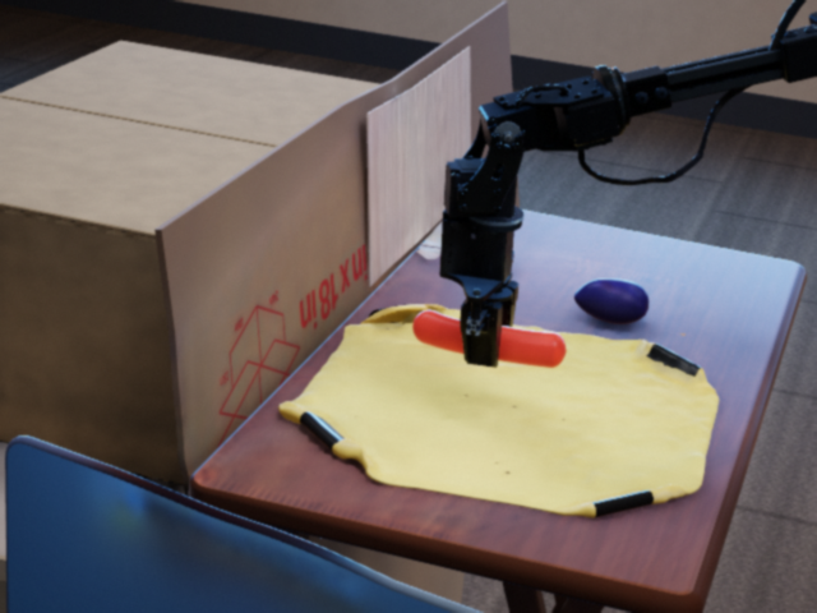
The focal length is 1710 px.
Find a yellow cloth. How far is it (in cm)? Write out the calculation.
Pixel: (545, 423)
Edge pixels: (314, 377), (708, 445)
Size in pixels = sqrt((708 - 314)**2 + (445 - 377)**2) = 400 px
Actual size ~ 29.4 cm
Depth = focal length * actual size / size in pixels = 1710 * 29.4 / 400 = 125.7 cm
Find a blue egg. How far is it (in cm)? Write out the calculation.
Pixel: (608, 303)
Edge pixels: (576, 301), (649, 301)
Size in pixels = 649 - 576 = 73 px
Actual size ~ 6.1 cm
Depth = focal length * actual size / size in pixels = 1710 * 6.1 / 73 = 142.9 cm
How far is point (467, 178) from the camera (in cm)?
116.3
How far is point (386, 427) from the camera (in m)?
1.217
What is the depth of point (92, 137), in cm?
147.6
